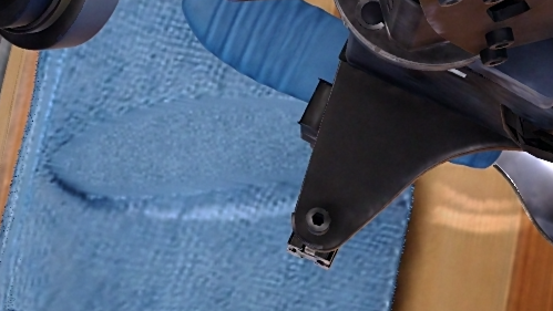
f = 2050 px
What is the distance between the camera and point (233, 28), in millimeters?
about 486 mm

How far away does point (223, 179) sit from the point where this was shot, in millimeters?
about 548 mm

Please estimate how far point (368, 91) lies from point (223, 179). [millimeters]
about 132 mm

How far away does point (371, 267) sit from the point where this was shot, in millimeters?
about 544 mm

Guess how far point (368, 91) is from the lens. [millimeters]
about 422 mm

